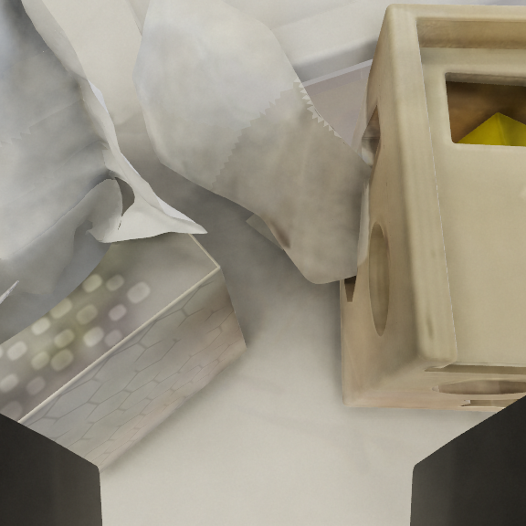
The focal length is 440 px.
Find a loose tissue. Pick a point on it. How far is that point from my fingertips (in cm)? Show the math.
Where the fingertips would meet: at (256, 496), depth ≈ 7.0 cm
Loose tissue: at (228, 84), depth ≈ 17.6 cm
Forward = object depth - fingertip depth = 17.6 - 7.0 = 10.6 cm
Right of the fingertips ≈ -1.4 cm
Down from the fingertips ≈ -10.8 cm
Distance = √(forward² + right² + down²) = √(10.6² + (-1.4)² + (-10.8)²) = 15.2 cm
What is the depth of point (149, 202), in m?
0.12
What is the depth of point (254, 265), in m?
0.28
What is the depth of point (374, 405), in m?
0.24
